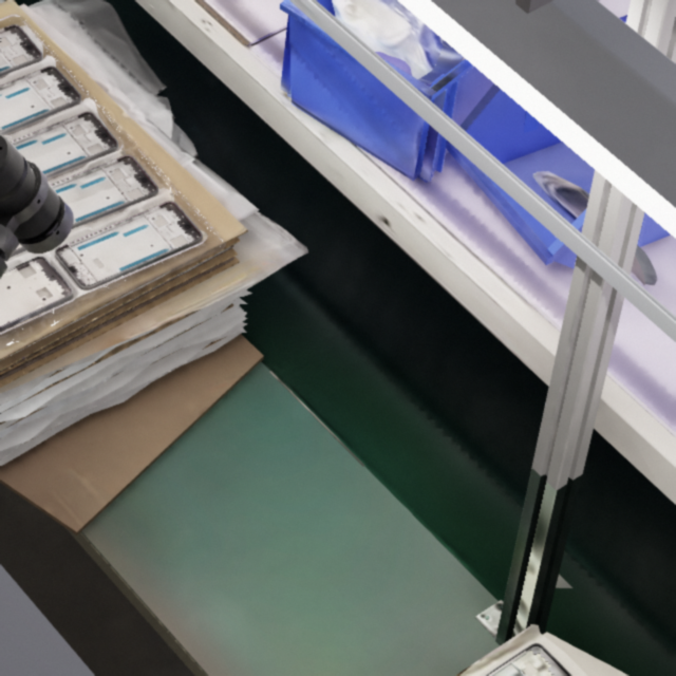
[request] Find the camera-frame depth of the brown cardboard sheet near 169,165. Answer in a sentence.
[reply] Along the camera's viewing axis, the brown cardboard sheet near 169,165 is 3.00 m out.
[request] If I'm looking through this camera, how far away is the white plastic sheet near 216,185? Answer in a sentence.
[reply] The depth of the white plastic sheet near 216,185 is 2.99 m.
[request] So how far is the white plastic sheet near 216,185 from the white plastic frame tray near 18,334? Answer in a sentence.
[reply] The white plastic sheet near 216,185 and the white plastic frame tray near 18,334 sit about 0.35 m from each other.
